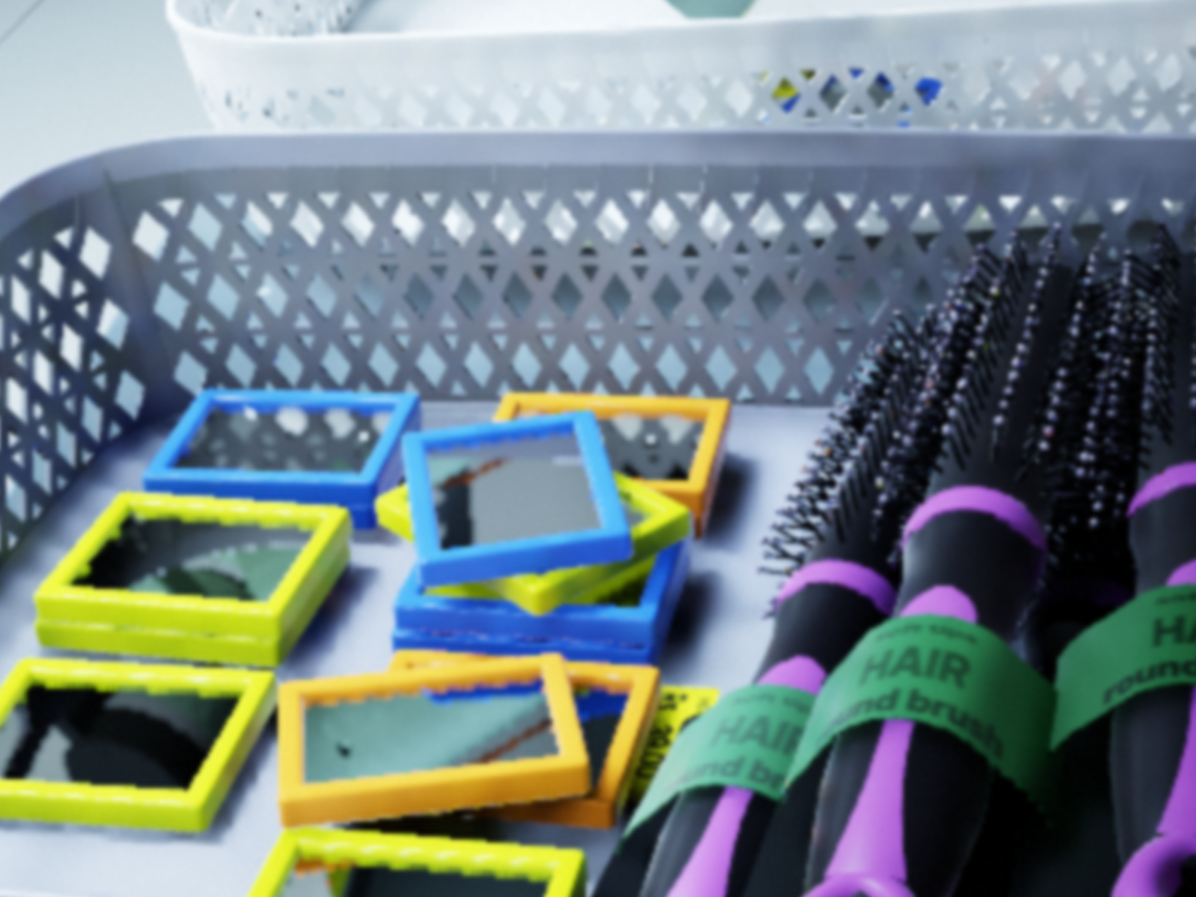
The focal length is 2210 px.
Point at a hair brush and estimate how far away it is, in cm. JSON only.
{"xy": [1170, 871], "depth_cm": 30.1}
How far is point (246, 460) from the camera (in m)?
0.488
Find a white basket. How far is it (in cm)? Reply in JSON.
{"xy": [1079, 37], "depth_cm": 55.4}
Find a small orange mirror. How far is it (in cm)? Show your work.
Location: (327, 735)
Opposite edges: (278, 756), (579, 724)
Apparent size = sqrt((579 - 278)^2 + (756 - 724)^2) = 303 px
True size ≈ 5.2 cm
Depth = focal length * true size / apparent size = 2210 * 5.2 / 303 = 37.9 cm
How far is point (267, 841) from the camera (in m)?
0.389
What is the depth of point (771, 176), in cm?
50.0
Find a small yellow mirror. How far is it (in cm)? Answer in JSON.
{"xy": [179, 741], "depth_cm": 40.8}
